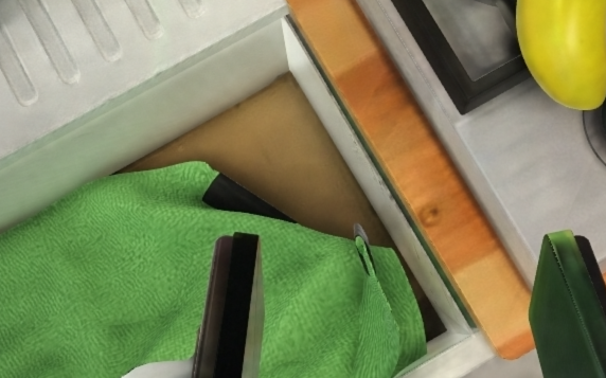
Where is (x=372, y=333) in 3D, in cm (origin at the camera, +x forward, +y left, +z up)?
(31.8, -2.7, -5.7)

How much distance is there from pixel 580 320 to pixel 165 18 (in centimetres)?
23.9

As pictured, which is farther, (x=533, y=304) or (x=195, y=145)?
(x=195, y=145)

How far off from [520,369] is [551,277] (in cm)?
75.9

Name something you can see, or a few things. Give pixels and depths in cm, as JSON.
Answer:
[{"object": "yellow banana", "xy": [571, 50], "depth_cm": 24.9}]

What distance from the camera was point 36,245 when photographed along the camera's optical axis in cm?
39.7

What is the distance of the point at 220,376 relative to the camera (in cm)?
11.3

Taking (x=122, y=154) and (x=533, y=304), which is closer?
(x=533, y=304)

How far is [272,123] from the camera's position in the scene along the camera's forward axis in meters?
0.408

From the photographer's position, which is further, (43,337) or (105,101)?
(43,337)

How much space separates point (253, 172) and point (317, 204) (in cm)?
3.7

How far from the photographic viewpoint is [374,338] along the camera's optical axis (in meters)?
0.314

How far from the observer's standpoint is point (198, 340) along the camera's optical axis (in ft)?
0.399

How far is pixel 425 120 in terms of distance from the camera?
0.310 m

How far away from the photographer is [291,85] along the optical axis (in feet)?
1.340

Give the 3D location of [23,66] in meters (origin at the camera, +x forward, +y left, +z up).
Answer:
(0.319, 0.109, 0.048)

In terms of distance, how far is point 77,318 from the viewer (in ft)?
1.239

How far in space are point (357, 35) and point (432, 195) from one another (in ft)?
0.227
